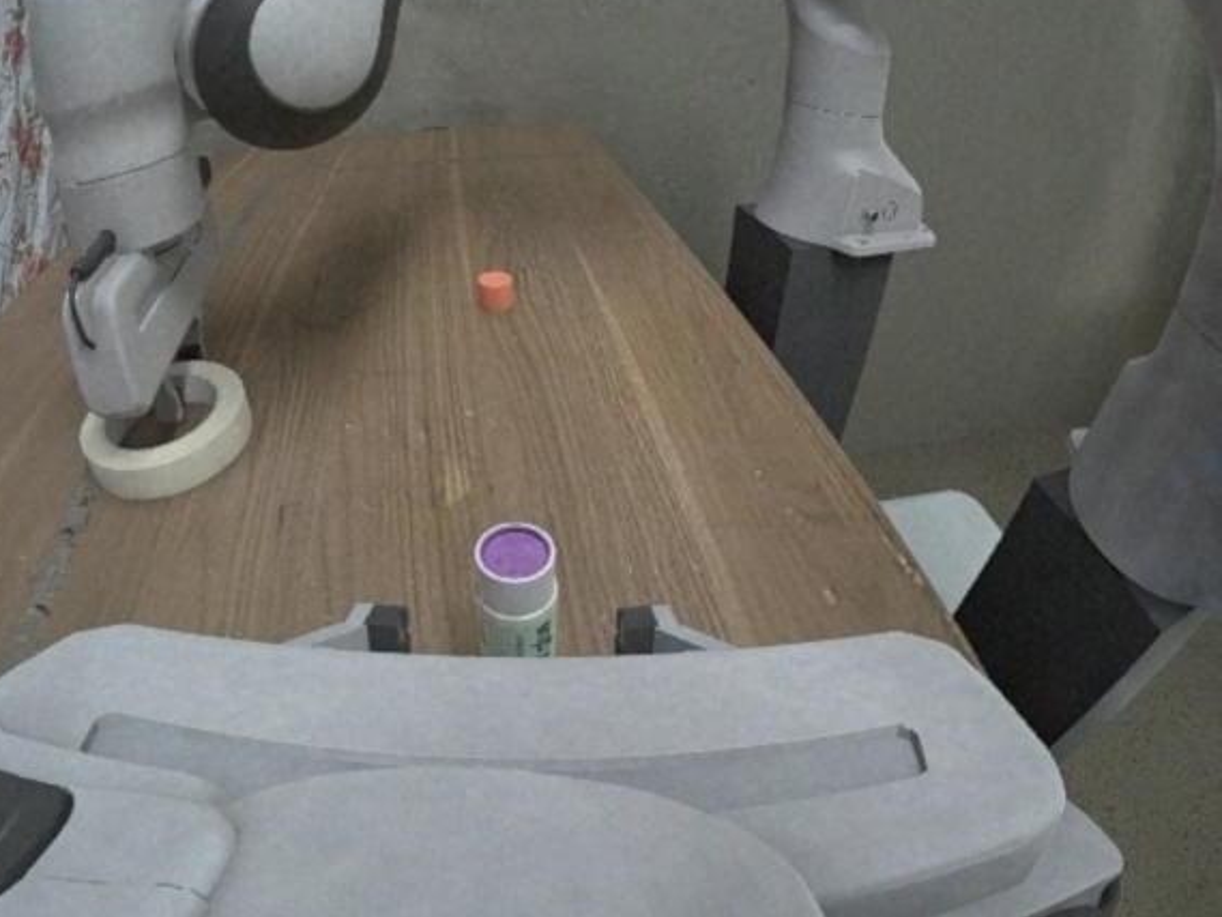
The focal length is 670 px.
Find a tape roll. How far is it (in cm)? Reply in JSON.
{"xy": [104, 454], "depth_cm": 33.8}
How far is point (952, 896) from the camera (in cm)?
6.1
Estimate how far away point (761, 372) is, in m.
0.451
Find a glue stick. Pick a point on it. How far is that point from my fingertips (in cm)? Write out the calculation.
Where the fingertips would meet: pixel (512, 629), depth ≈ 18.3 cm
Glue stick: pixel (507, 602), depth ≈ 19.4 cm
Ahead = object depth - fingertip depth = 19.4 - 18.3 = 1.1 cm
Right of the fingertips ≈ -0.2 cm
Down from the fingertips ≈ -0.4 cm
Total distance = sqrt(ahead^2 + right^2 + down^2) = sqrt(1.1^2 + (-0.2)^2 + (-0.4)^2) = 1.2 cm
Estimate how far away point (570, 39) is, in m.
1.018
